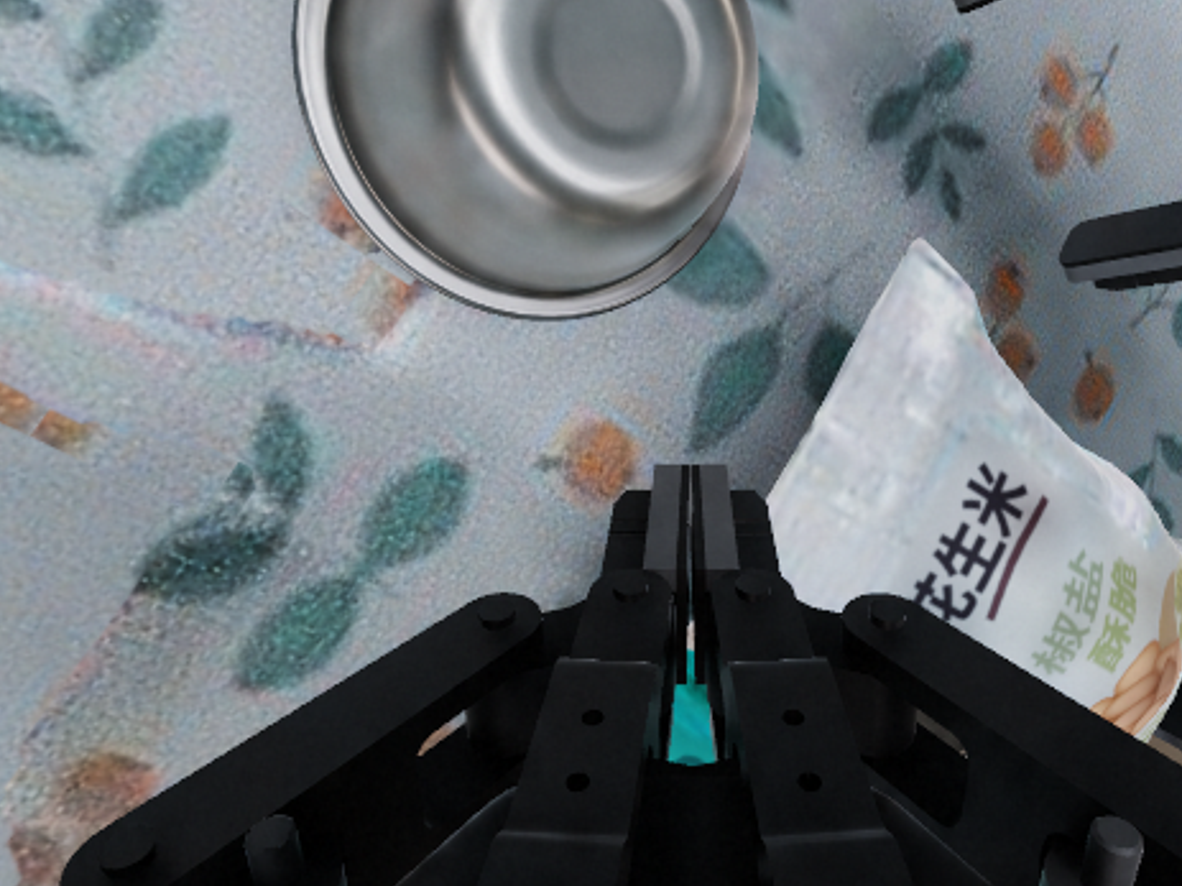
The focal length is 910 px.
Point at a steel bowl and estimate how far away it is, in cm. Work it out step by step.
Pixel: (580, 39)
Edges: (293, 75), (757, 75)
Apparent size = 757 - 293 = 464 px
True size ≈ 11.3 cm
Depth = focal length * true size / apparent size = 910 * 11.3 / 464 = 22.2 cm
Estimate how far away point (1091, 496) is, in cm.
26.2
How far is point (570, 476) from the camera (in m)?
0.271
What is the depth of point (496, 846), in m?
0.082
